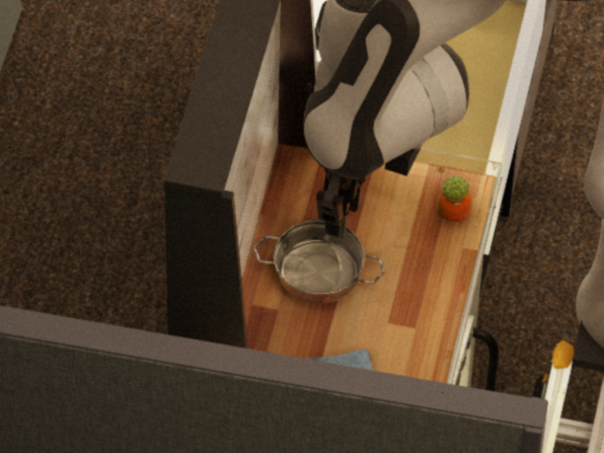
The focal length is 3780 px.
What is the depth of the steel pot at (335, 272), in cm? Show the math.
Physical size ~ 9.8 cm
Opposite edges: (287, 291), (349, 229)
Apparent size = sqrt((349 - 287)**2 + (291 - 229)**2) = 88 px
Distance from the camera = focal length * physical size / apparent size = 3780 * 9.8 / 88 = 421.0 cm
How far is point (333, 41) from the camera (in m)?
3.880
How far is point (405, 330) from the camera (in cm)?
407.2
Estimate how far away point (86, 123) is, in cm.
486.4
